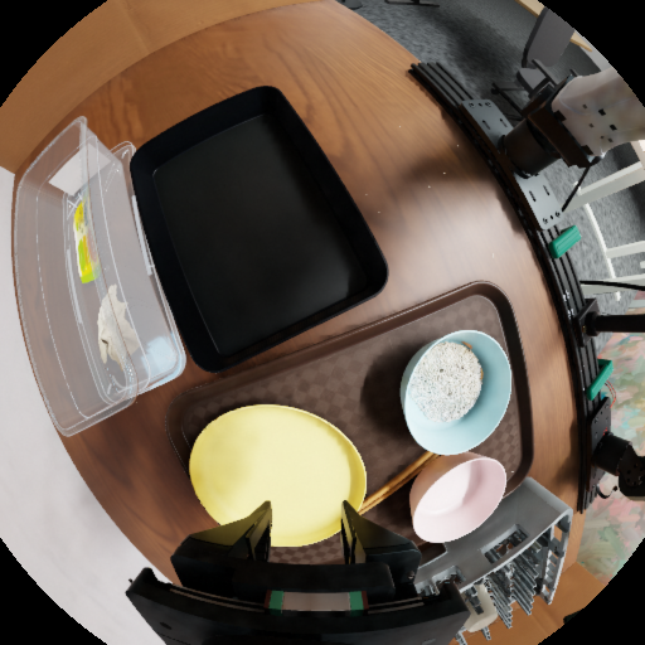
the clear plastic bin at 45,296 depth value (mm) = 177
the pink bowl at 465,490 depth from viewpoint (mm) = 260
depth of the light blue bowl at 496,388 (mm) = 231
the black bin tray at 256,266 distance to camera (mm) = 253
